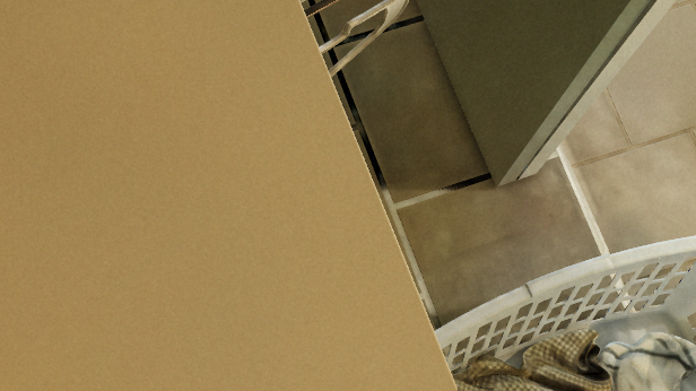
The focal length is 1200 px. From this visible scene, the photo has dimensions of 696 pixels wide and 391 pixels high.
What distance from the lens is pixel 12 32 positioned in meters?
0.618

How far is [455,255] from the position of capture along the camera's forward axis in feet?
6.419

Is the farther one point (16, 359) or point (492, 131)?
point (492, 131)

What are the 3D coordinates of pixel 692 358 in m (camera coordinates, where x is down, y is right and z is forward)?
(0.260, 0.547, 1.891)

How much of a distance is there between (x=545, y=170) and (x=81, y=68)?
1.478 m

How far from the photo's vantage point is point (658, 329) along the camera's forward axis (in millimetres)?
1946

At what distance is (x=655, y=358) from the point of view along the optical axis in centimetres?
187.0

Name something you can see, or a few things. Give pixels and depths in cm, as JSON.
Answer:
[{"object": "white towel", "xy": [661, 363], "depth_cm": 187.8}]

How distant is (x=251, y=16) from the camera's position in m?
0.634

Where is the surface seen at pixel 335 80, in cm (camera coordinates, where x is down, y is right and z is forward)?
(-19.4, -2.2, 203.3)

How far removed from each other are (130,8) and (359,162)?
144 mm

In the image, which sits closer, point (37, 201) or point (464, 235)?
point (37, 201)

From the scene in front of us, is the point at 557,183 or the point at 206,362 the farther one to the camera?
the point at 557,183

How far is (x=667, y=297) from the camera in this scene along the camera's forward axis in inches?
74.79

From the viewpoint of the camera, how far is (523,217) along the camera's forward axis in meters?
1.988

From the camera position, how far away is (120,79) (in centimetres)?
61.5

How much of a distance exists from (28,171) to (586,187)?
1.531 m

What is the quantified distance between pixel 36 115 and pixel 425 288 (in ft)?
4.506
